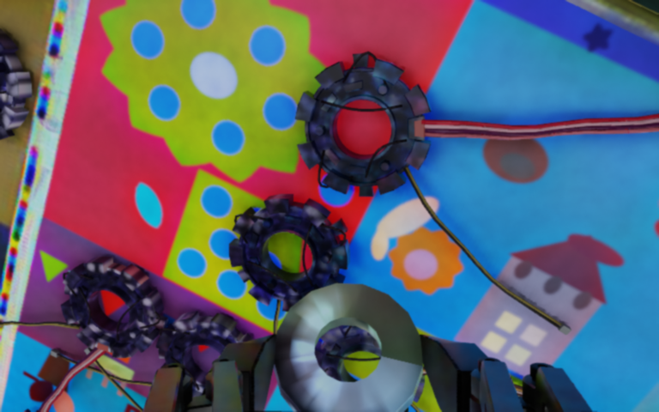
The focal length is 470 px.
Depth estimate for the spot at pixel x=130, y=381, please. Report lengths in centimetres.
roughly 29.6 centimetres

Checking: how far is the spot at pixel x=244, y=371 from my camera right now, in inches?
roughly 5.4 inches

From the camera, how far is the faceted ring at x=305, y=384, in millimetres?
roughly 180 millimetres

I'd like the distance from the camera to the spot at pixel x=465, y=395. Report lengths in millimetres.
roughly 136 millimetres

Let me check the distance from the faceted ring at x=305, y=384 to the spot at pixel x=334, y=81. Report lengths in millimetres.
roughly 129 millimetres

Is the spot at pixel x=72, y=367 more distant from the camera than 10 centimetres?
yes

